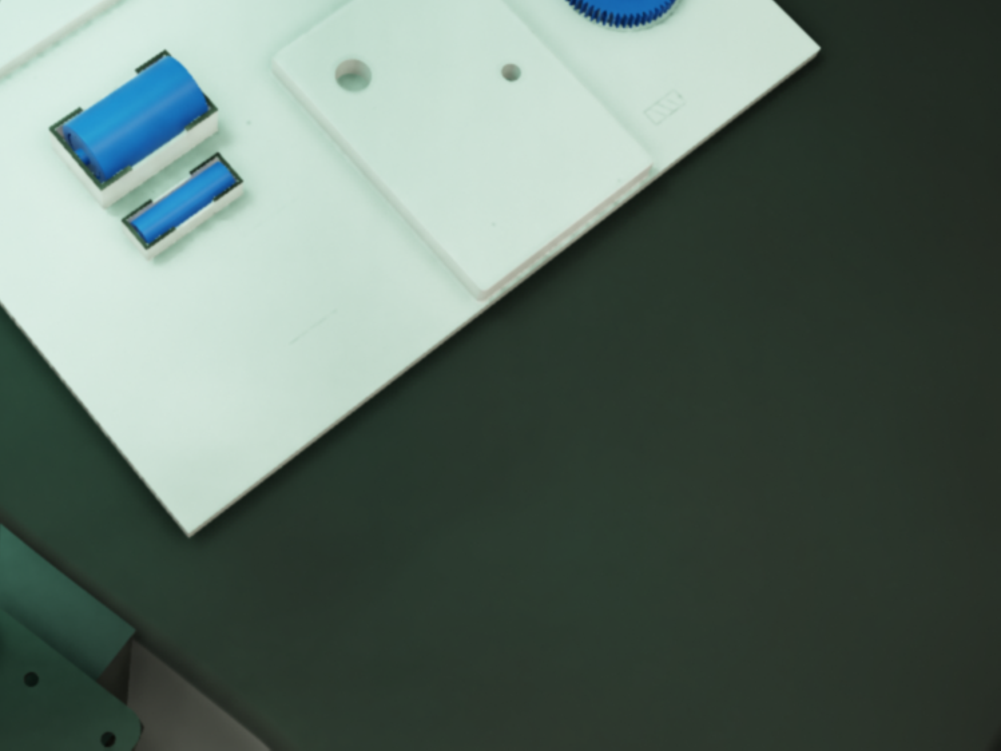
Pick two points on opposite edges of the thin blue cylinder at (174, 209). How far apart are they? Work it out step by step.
Physical size: about 5.0 cm
Opposite edges: (139, 234), (229, 171)
Apparent size = sqrt((229 - 139)^2 + (234 - 171)^2) = 110 px
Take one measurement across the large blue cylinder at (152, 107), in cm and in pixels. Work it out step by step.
Physical size: about 6.1 cm
Opposite edges: (80, 157), (194, 80)
Apparent size = sqrt((194 - 80)^2 + (157 - 80)^2) = 138 px
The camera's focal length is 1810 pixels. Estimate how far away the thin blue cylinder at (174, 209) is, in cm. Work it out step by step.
Distance from the camera = focal length * physical size / apparent size = 1810 * 5.0 / 110 = 82.3 cm
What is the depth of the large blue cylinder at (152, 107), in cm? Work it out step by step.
Distance from the camera = focal length * physical size / apparent size = 1810 * 6.1 / 138 = 80.0 cm
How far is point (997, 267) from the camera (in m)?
0.838
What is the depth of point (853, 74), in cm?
87.1
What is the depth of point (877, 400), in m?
0.811
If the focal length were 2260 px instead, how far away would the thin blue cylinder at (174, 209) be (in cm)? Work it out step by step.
Distance from the camera = focal length * physical size / apparent size = 2260 * 5.0 / 110 = 102.7 cm
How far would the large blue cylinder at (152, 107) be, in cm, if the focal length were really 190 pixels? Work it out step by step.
Distance from the camera = focal length * physical size / apparent size = 190 * 6.1 / 138 = 8.4 cm
